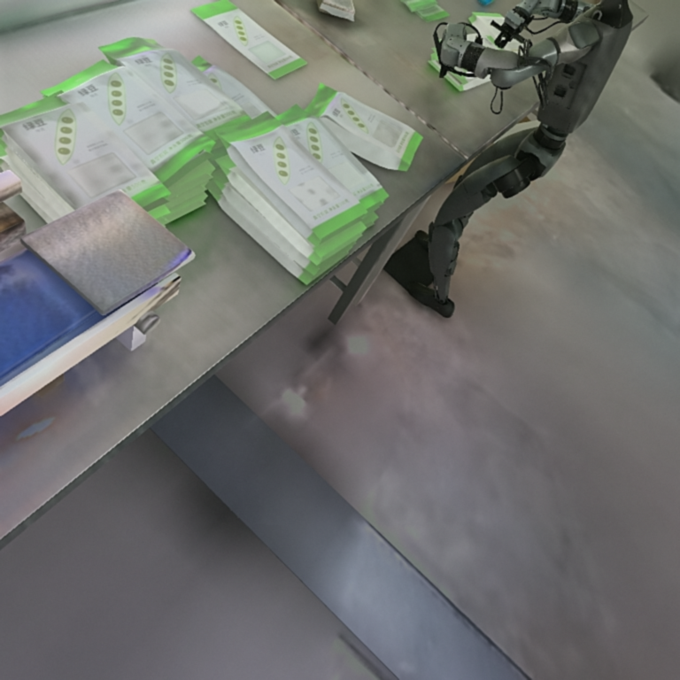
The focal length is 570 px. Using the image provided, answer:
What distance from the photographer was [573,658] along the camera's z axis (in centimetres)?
169.4

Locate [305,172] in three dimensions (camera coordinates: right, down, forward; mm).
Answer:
(-63, -301, 1026)

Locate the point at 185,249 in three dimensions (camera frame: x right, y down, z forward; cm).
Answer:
(-21.7, -12.7, 80.3)

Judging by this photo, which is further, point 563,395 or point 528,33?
point 563,395

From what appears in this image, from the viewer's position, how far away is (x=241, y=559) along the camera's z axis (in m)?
1.516

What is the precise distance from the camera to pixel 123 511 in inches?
58.14

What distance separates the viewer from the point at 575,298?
2576mm

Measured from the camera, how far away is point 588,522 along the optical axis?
1.965m

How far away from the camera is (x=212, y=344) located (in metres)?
0.927

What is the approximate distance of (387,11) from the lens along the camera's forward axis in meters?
1.714

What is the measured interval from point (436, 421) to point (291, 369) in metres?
0.529

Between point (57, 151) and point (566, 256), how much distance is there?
2.392 m

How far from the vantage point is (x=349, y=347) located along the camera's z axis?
199.8 centimetres

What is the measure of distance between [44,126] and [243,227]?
1.167ft

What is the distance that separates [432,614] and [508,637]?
0.249m

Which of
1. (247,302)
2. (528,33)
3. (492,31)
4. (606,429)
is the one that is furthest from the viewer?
(606,429)

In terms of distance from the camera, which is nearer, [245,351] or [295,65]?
[295,65]
